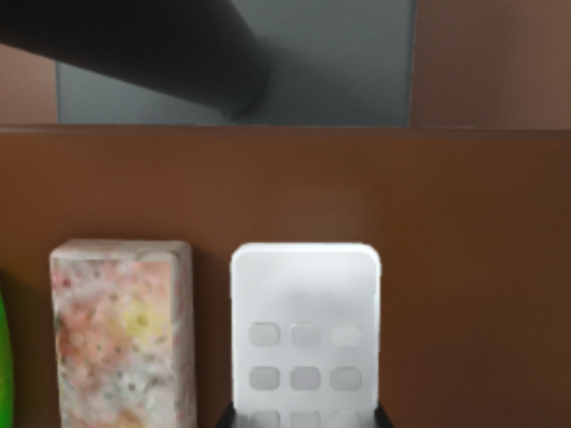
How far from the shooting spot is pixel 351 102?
2.101 feet

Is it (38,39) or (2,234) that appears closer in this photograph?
(2,234)

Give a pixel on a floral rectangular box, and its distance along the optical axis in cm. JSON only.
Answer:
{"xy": [102, 365], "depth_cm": 17.5}

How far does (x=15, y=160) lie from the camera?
184 mm

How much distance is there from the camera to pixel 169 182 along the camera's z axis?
17.8 centimetres

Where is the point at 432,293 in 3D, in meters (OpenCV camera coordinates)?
(0.061, 0.033, 0.172)

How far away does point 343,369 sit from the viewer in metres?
0.124

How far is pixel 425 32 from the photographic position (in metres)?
0.854

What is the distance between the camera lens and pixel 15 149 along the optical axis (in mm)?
183

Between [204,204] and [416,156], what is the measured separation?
0.289 ft

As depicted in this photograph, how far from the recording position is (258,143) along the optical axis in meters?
0.171

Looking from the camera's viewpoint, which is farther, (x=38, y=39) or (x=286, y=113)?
(x=286, y=113)

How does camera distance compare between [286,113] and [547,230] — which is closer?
[547,230]

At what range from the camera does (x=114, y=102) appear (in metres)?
0.684

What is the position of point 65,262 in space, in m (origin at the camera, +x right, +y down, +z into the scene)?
(-0.084, 0.018, 0.170)

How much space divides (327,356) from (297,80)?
1.890ft

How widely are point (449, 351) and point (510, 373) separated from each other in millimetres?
27

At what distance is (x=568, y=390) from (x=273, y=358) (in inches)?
5.28
